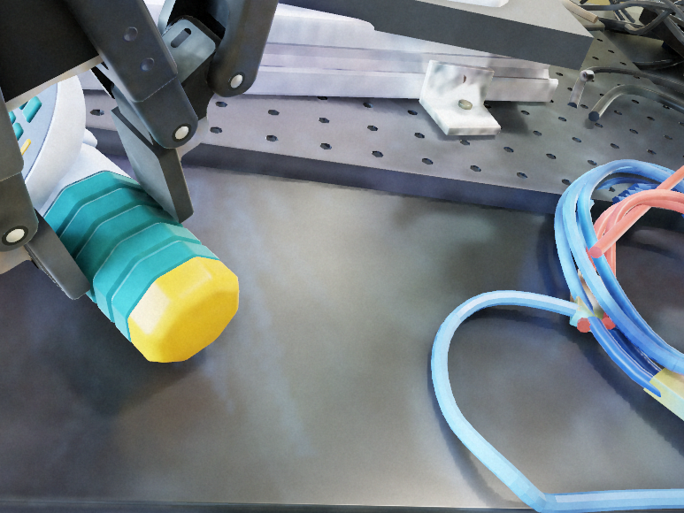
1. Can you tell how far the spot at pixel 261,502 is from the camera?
6.6 inches.
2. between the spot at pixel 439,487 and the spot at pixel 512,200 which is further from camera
The spot at pixel 512,200.
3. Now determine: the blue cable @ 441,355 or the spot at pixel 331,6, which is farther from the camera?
The spot at pixel 331,6.
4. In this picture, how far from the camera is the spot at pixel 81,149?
7.8 inches.
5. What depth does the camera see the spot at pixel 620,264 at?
11.3 inches.
